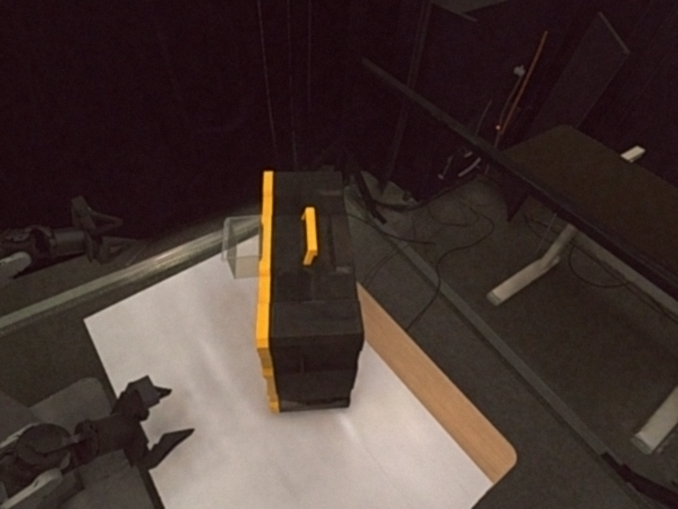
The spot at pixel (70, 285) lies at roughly 5.7 ft from the camera.
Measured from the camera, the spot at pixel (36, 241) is 5.5 ft away.
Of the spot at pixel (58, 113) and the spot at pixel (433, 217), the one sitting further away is the spot at pixel (433, 217).
